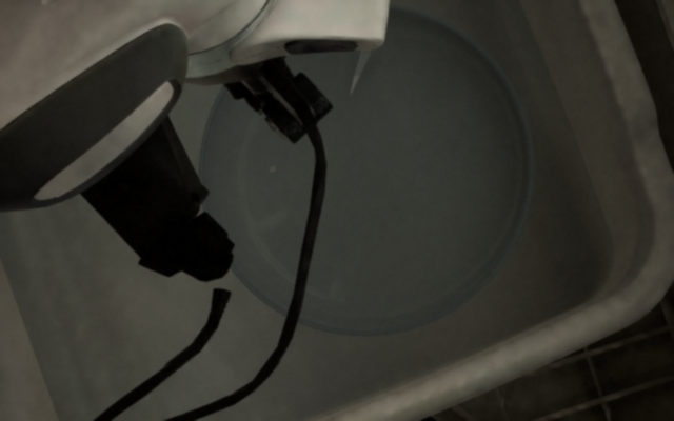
Question: Along the viewing direction, how far away is the metal sink grid seen at x=667, y=301? [inches] No need to be exact.
Answer: Approx. 44 inches

Question: Please give distance of pixel x=673, y=101 from the metal sink grid seen at x=667, y=301. [inches] No need to be exact.
Answer: Approx. 7 inches

Question: How far is pixel x=275, y=53 from me, looking through this camera? [inches] No need to be exact.
Answer: Approx. 33 inches

Question: Give the 3D distance separating pixel x=659, y=351 and pixel x=671, y=328. [inches] No need to be exact.
Answer: Approx. 1 inch

Question: Give me the range from the camera to pixel x=659, y=351. [inches] No need to be exact.
Answer: Approx. 44 inches

Question: Estimate the camera's range to pixel x=649, y=100. [inches] No need to be exact.
Answer: Approx. 37 inches

Question: Is pixel x=649, y=261 nearer to the camera than pixel x=671, y=328, or the other way round?
Answer: Pixel x=649, y=261

Question: Looking at this photo, is pixel x=123, y=81 or pixel x=673, y=101 farther from where the picture was taken?
Answer: Pixel x=673, y=101

